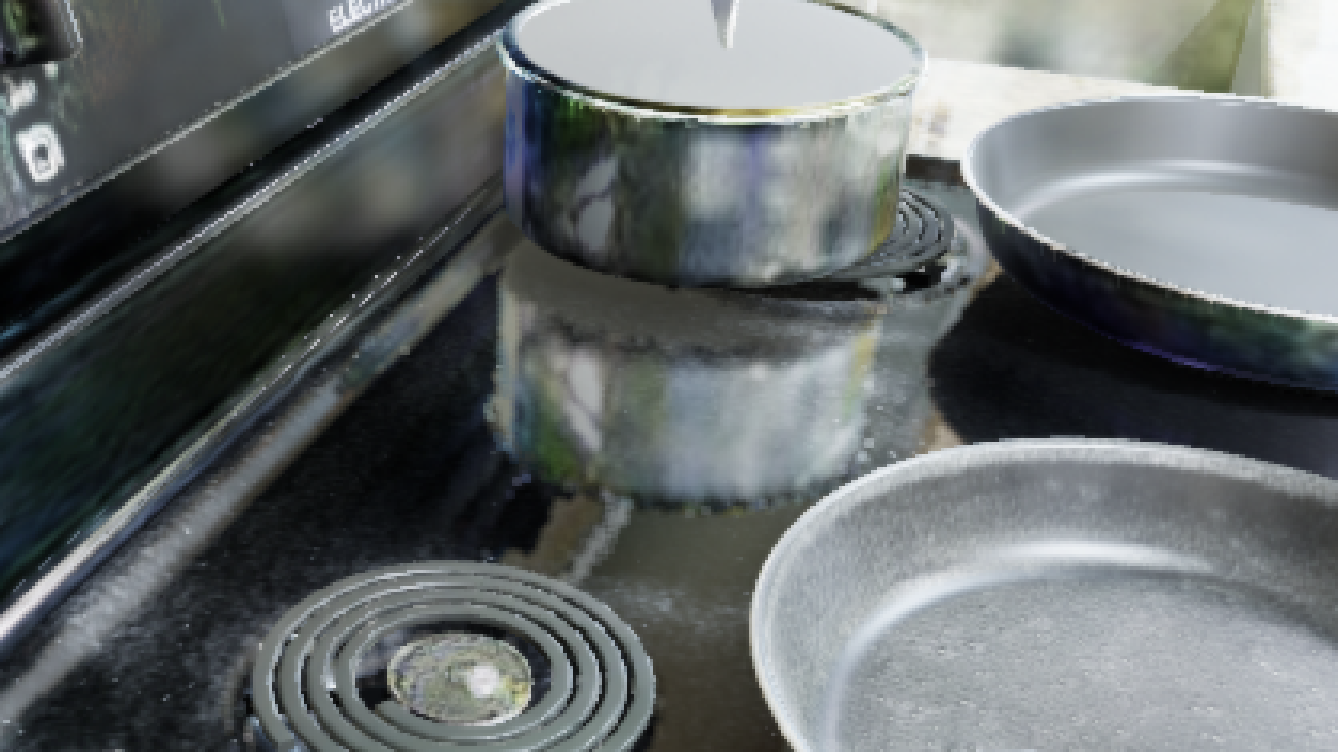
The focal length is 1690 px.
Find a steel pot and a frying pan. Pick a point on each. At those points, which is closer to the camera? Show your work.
Steel pot: pixel (622, 168), depth ≈ 80.9 cm
Frying pan: pixel (1105, 209), depth ≈ 93.9 cm
Comparison: 80.9 < 93.9
Answer: steel pot
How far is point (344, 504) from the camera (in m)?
0.681
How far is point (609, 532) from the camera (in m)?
0.665
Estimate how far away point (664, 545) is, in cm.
65.7
